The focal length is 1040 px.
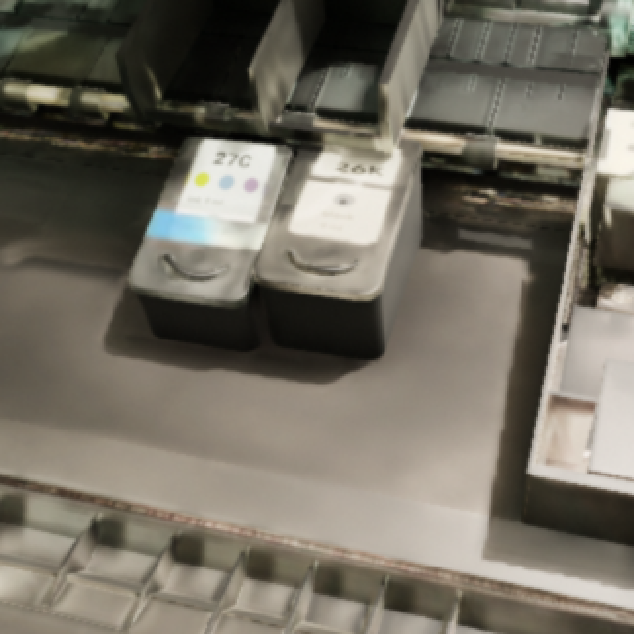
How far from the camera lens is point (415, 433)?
0.848 ft

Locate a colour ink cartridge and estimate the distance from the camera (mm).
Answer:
(212,241), 274 mm

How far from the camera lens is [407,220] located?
0.284 metres

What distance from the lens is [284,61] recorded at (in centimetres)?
29.3

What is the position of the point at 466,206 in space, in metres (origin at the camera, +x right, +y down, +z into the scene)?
(0.046, -0.034, 0.323)

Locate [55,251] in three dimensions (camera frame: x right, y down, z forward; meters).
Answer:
(-0.080, -0.020, 0.320)

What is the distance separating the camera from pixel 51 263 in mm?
316

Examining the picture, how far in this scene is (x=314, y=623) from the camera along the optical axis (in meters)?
0.242

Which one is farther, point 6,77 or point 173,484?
point 6,77

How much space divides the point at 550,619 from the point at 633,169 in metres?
0.118

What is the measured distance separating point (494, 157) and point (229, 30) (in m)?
0.099

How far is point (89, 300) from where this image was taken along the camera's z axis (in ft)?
0.992

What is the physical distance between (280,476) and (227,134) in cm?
11.4

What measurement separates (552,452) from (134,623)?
10.6 cm

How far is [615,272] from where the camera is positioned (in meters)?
0.295

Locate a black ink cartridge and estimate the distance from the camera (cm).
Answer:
(366, 226), 26.8 cm

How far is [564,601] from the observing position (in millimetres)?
236
